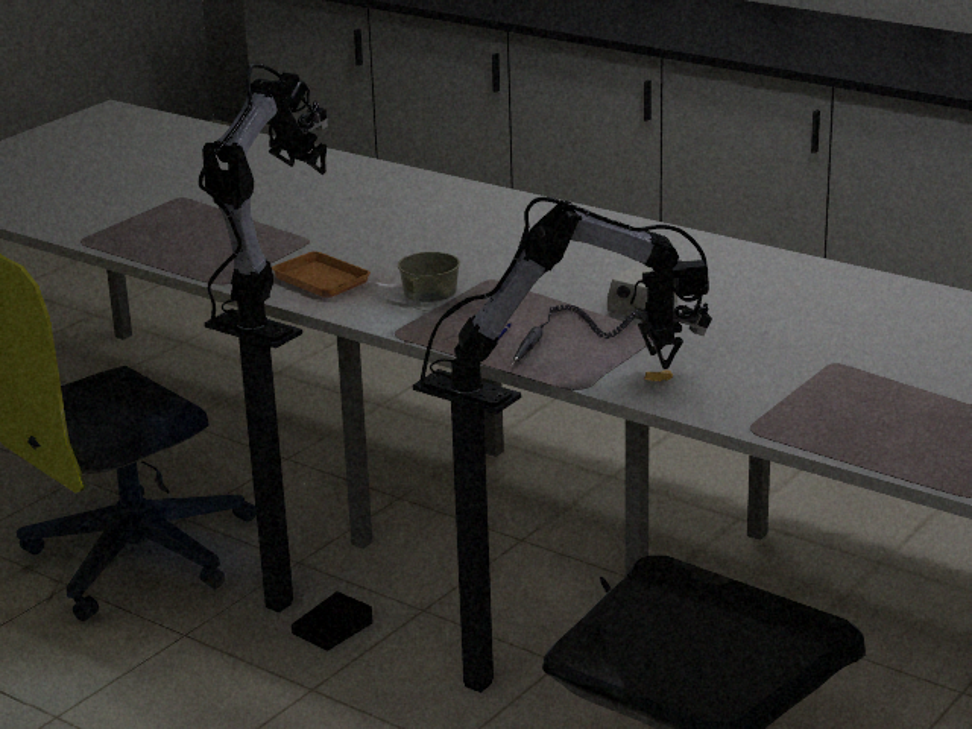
Prompt: Looking at the picture, what's the actual width of the black box at x=339, y=626? A rough figure will do. Say it as you would aloud.
Response: Seventeen centimetres

Prompt: What's the actual width across the green basket? A rough figure will do. Say it as you would aloud.
Response: Thirteen centimetres

Prompt: Tell me the distance from the viewpoint to the chair at x=38, y=426. A rough figure will do. Say it as you would aloud.
Response: Four hundred seventy-five centimetres

Prompt: depth of the green basket
A rough figure will do. Say it as you would aloud.
Response: Four hundred sixty-four centimetres

